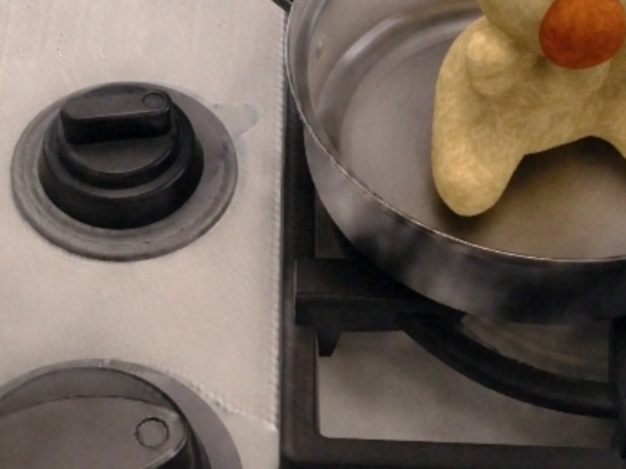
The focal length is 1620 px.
Q: Tell me if the stove knob at (136, 155) would slide into a 6 centimeters opening without touching the sides.
Options: Yes | No
A: Yes
Q: What's the depth to the stove knob at (136, 155)?
Options: 70.0 centimeters | 16.5 centimeters | 34.0 centimeters
A: 34.0 centimeters
